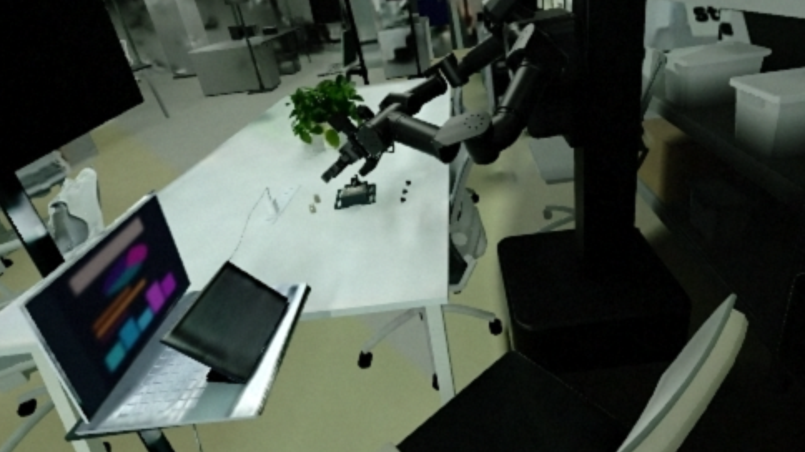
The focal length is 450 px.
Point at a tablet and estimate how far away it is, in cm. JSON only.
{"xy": [202, 334], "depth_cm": 71.3}
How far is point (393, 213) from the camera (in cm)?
142.8
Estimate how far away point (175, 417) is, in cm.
67.8
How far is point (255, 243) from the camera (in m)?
1.357
